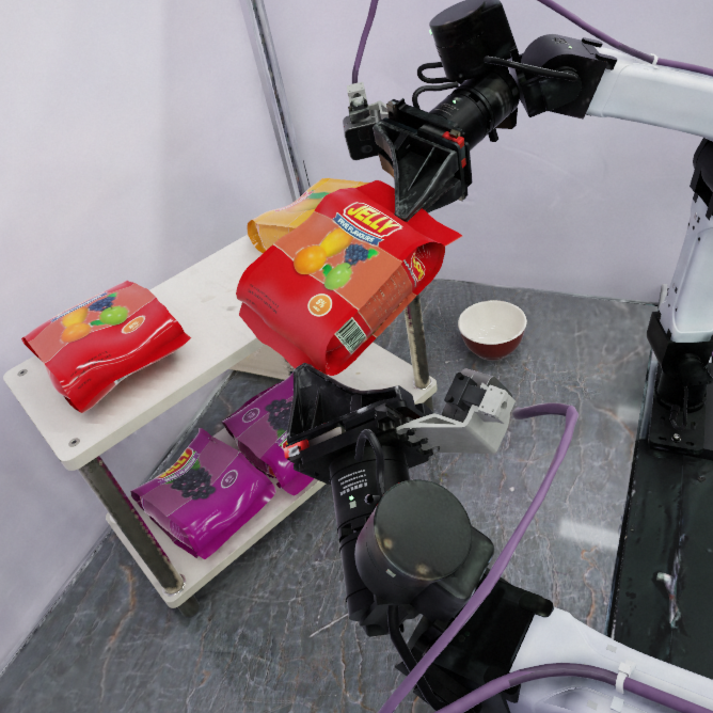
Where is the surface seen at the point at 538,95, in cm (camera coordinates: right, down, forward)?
(17.9, -25.6, 62.3)

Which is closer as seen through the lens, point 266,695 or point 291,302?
point 291,302

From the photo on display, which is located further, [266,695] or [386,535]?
[266,695]

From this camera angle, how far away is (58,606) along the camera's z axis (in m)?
0.914

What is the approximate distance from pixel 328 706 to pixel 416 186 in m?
0.595

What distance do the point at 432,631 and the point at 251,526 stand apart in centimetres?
53.7

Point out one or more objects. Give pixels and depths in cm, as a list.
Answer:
- red candy bag (343, 305): 52.4 cm
- round bowl (487, 328): 116.6 cm
- purple candy bag (186, 510): 85.8 cm

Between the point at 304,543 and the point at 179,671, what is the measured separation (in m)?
0.222

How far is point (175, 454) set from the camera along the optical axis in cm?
109.0

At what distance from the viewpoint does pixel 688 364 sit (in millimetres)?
854

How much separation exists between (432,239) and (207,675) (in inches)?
24.01

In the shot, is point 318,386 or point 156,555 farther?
point 156,555

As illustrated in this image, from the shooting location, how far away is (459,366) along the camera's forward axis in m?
1.128

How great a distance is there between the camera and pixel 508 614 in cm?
39.7

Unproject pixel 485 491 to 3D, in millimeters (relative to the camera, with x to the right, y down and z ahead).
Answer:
(186, 195, 932)

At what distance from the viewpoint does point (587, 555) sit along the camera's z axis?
2.738 ft

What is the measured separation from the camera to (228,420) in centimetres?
96.2

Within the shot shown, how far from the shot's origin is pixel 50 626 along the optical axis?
2.932 feet
